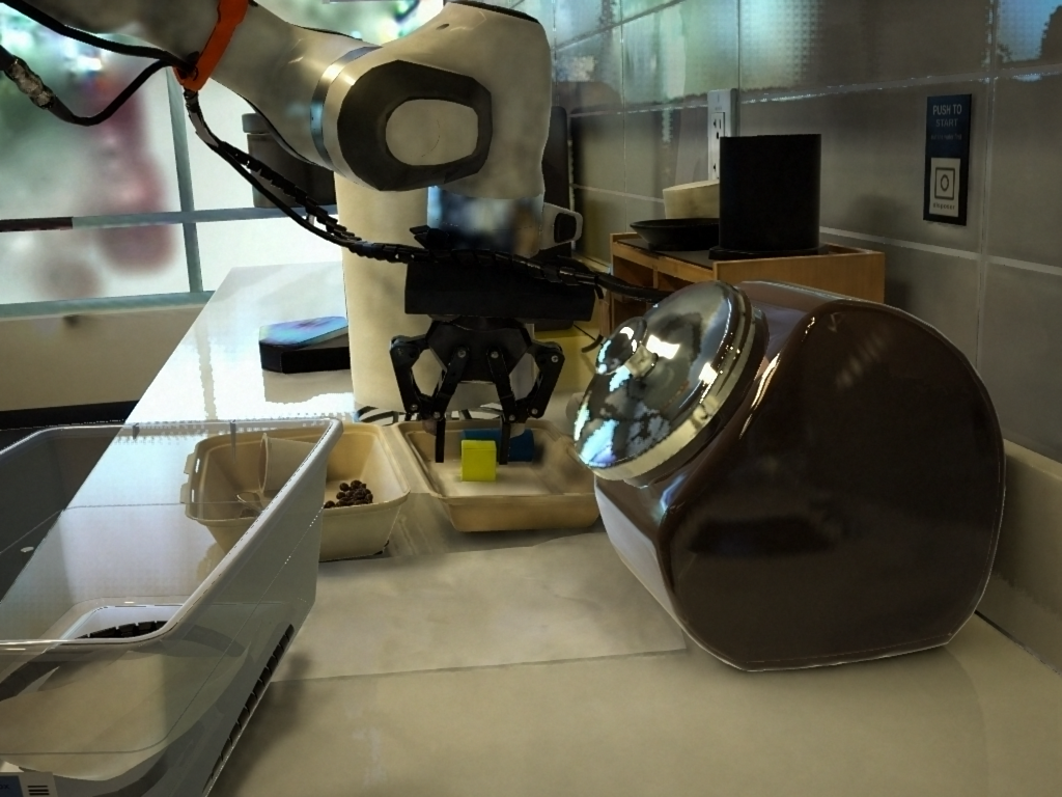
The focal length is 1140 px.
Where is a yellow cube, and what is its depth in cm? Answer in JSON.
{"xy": [482, 464], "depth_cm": 93.3}
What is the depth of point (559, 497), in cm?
82.0
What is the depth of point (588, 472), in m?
0.894
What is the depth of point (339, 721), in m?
0.579
